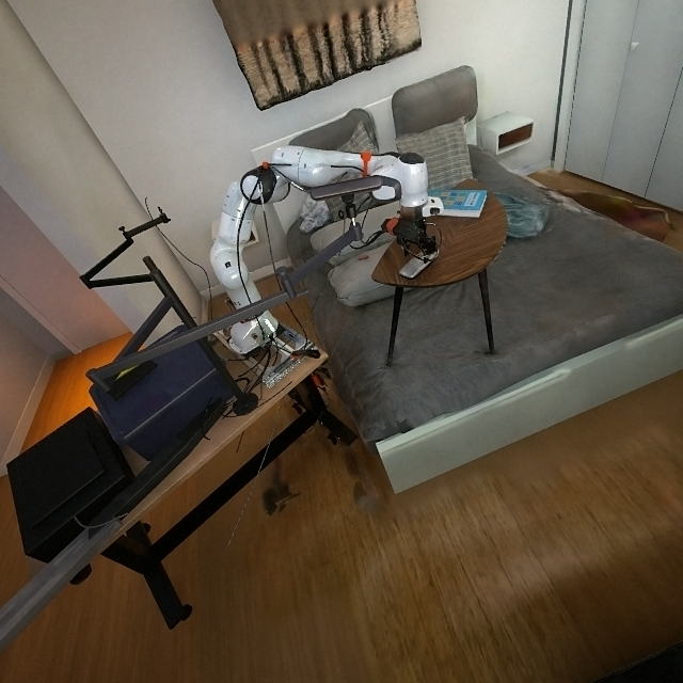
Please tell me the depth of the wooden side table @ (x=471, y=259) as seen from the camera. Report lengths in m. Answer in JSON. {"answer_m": 1.35}
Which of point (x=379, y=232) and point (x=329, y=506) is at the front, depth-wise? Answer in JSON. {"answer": "point (x=379, y=232)"}
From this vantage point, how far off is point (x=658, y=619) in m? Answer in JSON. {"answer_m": 1.32}
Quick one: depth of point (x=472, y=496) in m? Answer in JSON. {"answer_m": 1.75}
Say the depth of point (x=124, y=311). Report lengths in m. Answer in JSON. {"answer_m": 2.11}
